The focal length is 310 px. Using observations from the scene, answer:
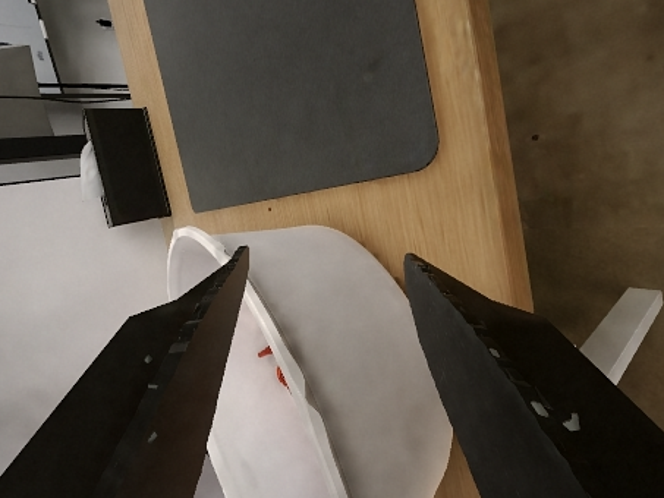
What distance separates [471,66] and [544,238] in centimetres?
81.3

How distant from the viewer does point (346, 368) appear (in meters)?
0.137

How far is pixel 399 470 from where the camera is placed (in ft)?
0.454

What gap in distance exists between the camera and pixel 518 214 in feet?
0.492

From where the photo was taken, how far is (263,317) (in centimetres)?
12.3

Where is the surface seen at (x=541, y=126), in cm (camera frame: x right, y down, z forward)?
(47.7, -29.0, 72.0)

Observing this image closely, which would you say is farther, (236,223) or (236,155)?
(236,223)

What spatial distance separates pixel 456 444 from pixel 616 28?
81.0 centimetres

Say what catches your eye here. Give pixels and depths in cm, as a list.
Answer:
- black tissue box [131,150]: 49.9 cm
- dark gray table mat [279,34]: 19.7 cm

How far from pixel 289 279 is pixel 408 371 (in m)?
0.070

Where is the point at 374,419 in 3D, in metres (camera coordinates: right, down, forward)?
(0.015, 0.066, 0.135)

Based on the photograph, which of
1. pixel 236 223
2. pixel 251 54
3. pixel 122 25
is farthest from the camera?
pixel 122 25

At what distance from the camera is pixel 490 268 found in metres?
0.147

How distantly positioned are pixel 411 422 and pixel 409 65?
0.161m

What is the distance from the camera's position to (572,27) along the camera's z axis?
0.622 metres

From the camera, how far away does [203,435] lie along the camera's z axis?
46 millimetres

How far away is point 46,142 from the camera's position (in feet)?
1.958

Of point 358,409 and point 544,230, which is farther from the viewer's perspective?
point 544,230
